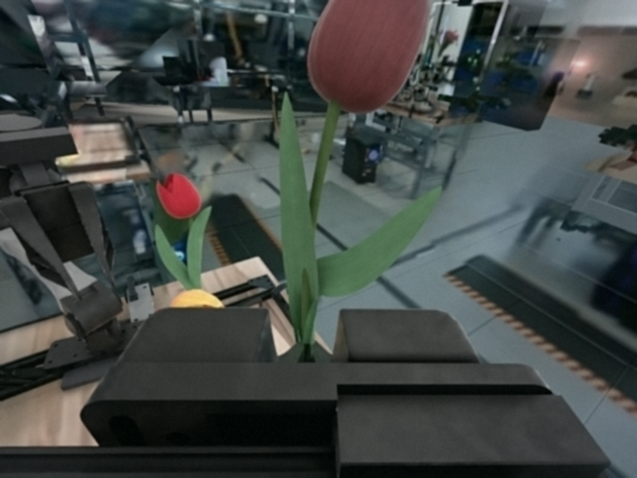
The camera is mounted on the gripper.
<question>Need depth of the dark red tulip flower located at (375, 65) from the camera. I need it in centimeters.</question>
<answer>8.9 cm from the camera.</answer>
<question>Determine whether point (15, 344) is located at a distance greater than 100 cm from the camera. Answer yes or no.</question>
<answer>No.</answer>
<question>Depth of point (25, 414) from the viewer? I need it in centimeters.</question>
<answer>Somewhere near 52.2 cm.</answer>
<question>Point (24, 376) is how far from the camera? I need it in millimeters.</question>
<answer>538 mm, roughly.</answer>
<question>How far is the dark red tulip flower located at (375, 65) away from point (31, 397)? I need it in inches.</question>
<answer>My estimate is 31.3 in.</answer>
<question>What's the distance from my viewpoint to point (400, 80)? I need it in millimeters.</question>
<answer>Its depth is about 98 mm.</answer>
